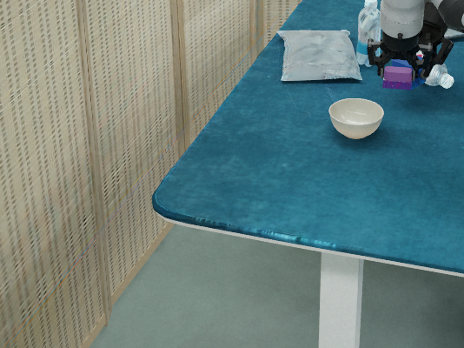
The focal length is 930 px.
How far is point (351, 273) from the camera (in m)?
1.870
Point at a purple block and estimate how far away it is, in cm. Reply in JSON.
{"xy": [401, 76], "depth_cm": 199.8}
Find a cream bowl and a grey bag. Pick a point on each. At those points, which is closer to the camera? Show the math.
Cream bowl: at (348, 122), depth: about 204.4 cm
Grey bag: at (317, 45), depth: about 236.4 cm
Depths: 204.4 < 236.4
Closer to the camera: cream bowl
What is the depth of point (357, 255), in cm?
166.4
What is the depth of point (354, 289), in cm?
188.5
